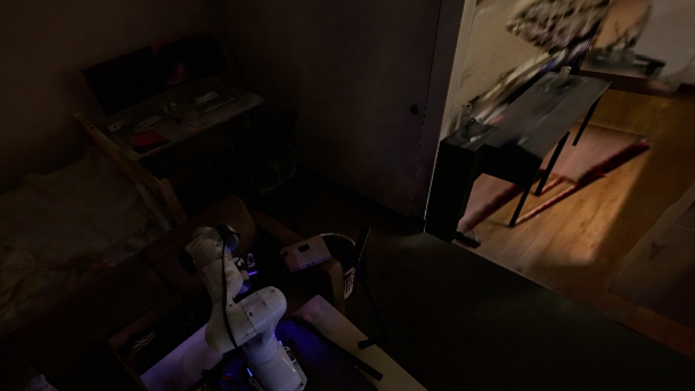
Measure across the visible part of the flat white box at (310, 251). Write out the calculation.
Physical size: about 22.9 cm
Opposite edges: (285, 261), (326, 246)
Size in the image = sqrt((326 - 285)^2 + (261 - 246)^2) = 44 px
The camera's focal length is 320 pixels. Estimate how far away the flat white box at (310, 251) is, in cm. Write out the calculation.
Depth = focal length * physical size / size in the image = 320 * 22.9 / 44 = 166.5 cm
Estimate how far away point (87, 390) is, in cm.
148.9
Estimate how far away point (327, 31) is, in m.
2.273
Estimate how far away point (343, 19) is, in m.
2.132
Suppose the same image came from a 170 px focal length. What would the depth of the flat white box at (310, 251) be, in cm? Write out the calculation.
Depth = focal length * physical size / size in the image = 170 * 22.9 / 44 = 88.5 cm
